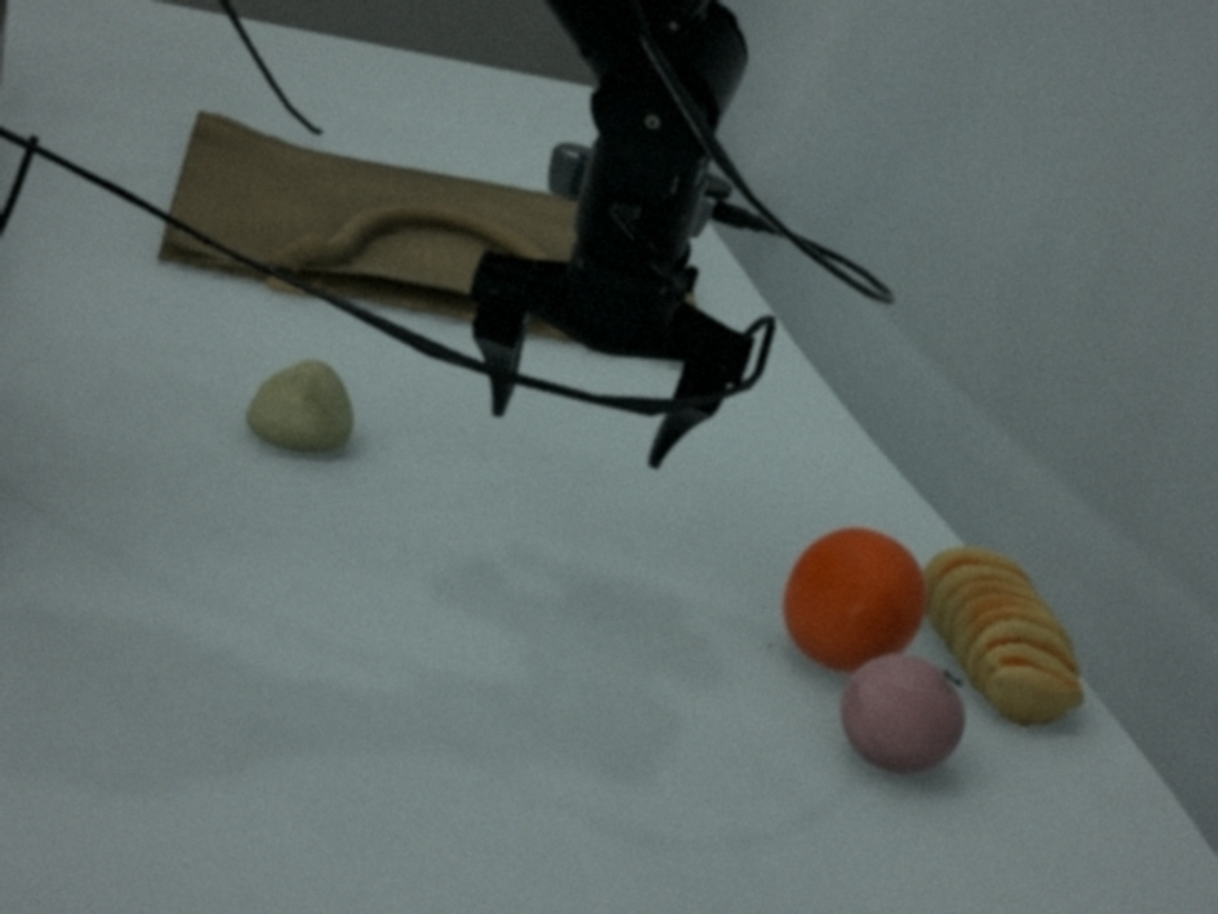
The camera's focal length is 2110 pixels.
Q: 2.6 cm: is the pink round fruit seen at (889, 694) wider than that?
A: Yes
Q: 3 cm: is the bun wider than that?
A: Yes
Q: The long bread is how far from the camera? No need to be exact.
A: The long bread appears at a camera distance of 114 cm.
